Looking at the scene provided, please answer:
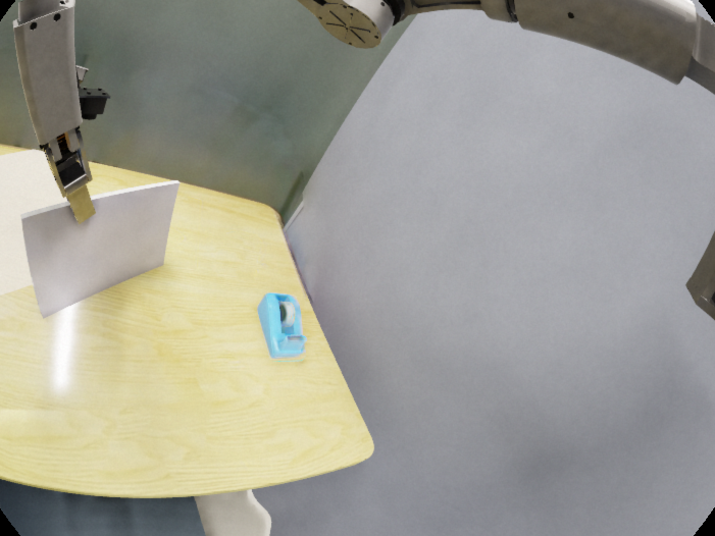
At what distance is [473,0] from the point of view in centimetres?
14.0

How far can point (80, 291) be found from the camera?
0.845 feet

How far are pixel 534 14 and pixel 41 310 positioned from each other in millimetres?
527

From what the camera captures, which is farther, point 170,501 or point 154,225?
point 170,501

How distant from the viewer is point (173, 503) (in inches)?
17.58

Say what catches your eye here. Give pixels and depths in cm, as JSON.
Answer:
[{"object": "blue tape dispenser", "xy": [291, 345], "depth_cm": 39.8}, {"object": "white paperback book", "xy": [106, 249], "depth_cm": 27.2}]

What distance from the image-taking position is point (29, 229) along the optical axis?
0.156 m

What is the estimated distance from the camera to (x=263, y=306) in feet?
1.418

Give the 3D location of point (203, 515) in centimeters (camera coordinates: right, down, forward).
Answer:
(-47.6, 76.9, 60.9)

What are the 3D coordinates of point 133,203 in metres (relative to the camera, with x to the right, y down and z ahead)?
(-0.265, -0.076, 0.276)

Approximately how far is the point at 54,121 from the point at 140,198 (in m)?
0.178

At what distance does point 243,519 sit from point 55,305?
0.884m

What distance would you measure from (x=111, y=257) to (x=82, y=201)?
109mm

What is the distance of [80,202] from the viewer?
0.647ft

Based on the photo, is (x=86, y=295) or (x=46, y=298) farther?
(x=86, y=295)

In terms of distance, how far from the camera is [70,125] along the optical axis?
127 millimetres

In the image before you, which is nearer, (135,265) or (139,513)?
(135,265)

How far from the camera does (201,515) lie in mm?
606
